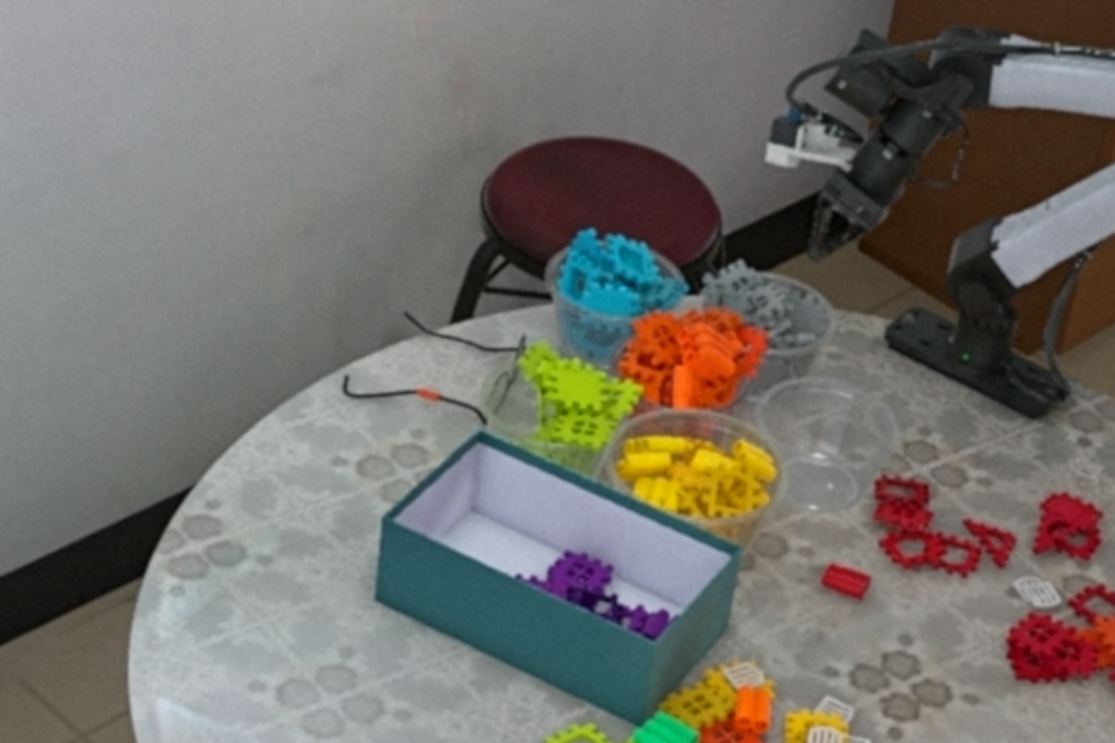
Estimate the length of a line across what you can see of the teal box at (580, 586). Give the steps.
Real size ≈ 31.1 cm
Edges: (398, 502), (712, 647)
Size in pixels = √((712 − 398)² + (647 − 502)²) = 346 px
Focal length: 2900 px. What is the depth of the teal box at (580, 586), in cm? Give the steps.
Depth = focal length × real size ÷ size in pixels = 2900 × 31.1 ÷ 346 = 260.7 cm
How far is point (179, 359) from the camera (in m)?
3.57
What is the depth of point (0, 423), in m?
3.40
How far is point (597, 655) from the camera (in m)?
2.51
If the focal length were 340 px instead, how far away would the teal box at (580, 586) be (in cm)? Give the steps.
Depth = focal length × real size ÷ size in pixels = 340 × 31.1 ÷ 346 = 30.6 cm
